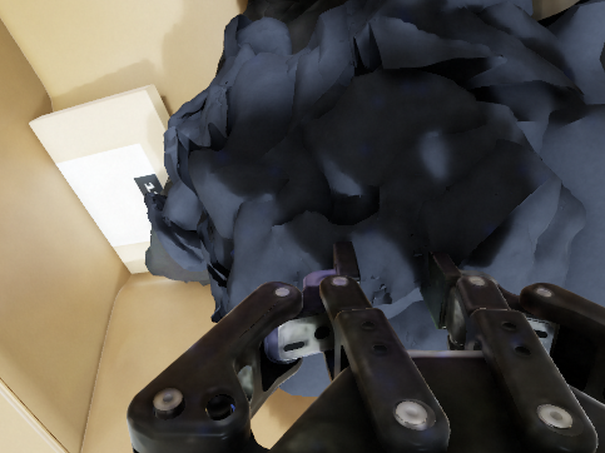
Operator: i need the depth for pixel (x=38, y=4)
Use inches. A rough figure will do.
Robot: approx. 17 in
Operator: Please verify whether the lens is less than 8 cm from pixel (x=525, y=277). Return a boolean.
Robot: false
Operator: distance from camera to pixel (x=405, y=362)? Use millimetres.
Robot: approx. 83 mm
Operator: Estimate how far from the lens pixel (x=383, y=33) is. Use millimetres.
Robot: approx. 159 mm
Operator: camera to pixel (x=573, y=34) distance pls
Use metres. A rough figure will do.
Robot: approx. 0.21 m
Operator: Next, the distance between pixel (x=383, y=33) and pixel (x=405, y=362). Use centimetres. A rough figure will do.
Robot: approx. 13 cm
